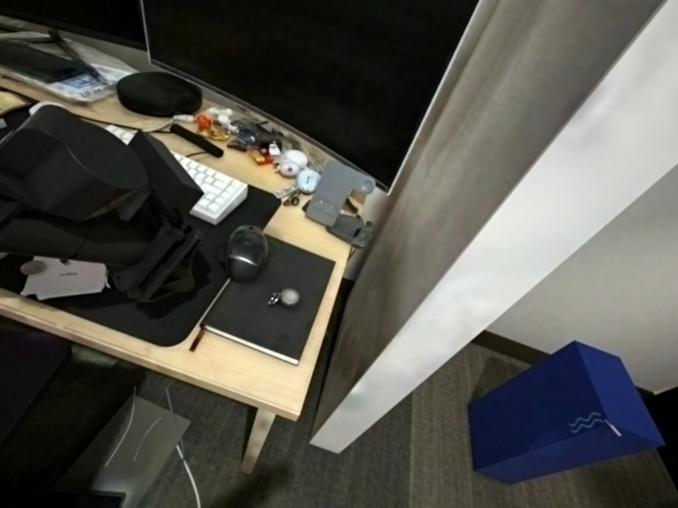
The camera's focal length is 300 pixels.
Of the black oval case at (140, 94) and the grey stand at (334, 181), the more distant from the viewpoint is the black oval case.
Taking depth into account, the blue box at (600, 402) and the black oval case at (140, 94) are 1398 millimetres apart.
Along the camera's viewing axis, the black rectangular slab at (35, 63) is 702 millimetres out.
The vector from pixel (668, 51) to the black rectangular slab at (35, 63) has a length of 1108 millimetres.
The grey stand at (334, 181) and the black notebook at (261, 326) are 342 millimetres apart.
